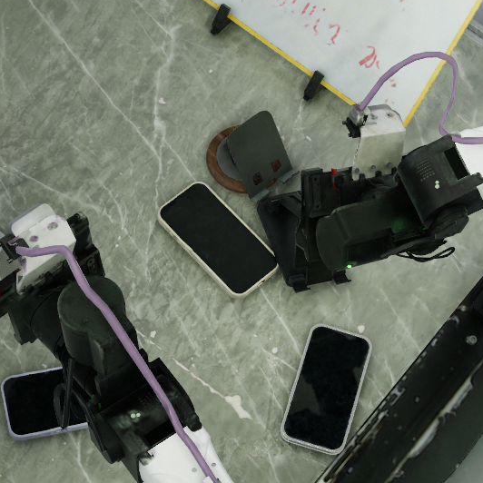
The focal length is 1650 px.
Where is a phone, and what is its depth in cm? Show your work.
Location: (221, 239)
Endpoints: (176, 195), (261, 284)
Size in pixels = √((261 - 176)² + (284 - 195)²) = 123 px
Real size ≈ 15.3 cm
Distance from the camera = focal length × real size / size in pixels = 1650 × 15.3 / 123 = 205.2 cm
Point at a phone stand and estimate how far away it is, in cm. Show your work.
Location: (240, 166)
Endpoints: (214, 179), (283, 145)
Size in pixels = √((283 - 214)² + (179 - 145)²) = 77 px
Real size ≈ 9.4 cm
Distance from the camera = focal length × real size / size in pixels = 1650 × 9.4 / 77 = 201.4 cm
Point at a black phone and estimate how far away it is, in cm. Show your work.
Location: (332, 365)
Endpoints: (295, 379), (358, 398)
Size in pixels = √((358 - 295)² + (398 - 379)²) = 66 px
Real size ≈ 7.6 cm
Distance from the camera = focal length × real size / size in pixels = 1650 × 7.6 / 66 = 190.0 cm
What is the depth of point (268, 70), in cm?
210.4
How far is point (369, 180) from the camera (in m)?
1.769
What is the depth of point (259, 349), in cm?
192.4
